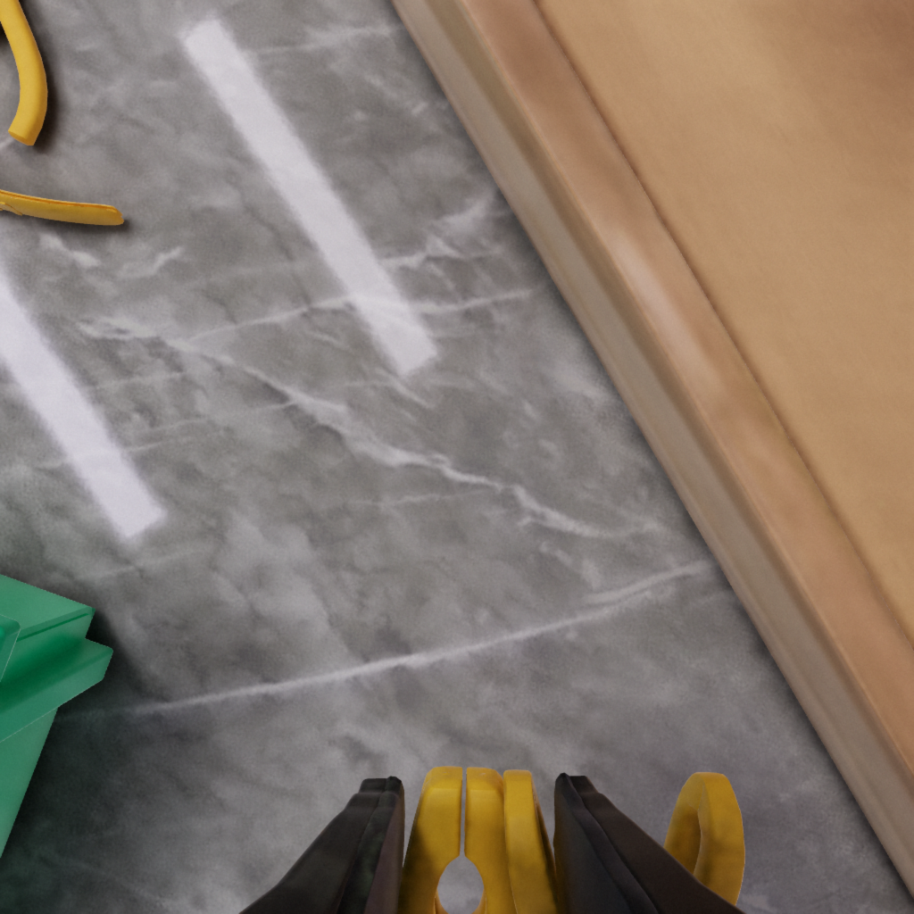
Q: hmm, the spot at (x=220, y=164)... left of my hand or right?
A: Left
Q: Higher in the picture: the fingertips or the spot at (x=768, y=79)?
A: The spot at (x=768, y=79)
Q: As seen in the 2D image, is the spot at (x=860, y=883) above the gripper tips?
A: Nope
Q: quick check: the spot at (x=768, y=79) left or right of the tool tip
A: Right
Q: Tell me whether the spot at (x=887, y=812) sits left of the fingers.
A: Nope
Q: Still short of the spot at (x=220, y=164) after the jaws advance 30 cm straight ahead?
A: Nope
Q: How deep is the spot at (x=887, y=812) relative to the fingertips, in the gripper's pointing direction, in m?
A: 0.057 m
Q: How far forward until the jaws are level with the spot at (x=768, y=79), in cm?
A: 19.0 cm
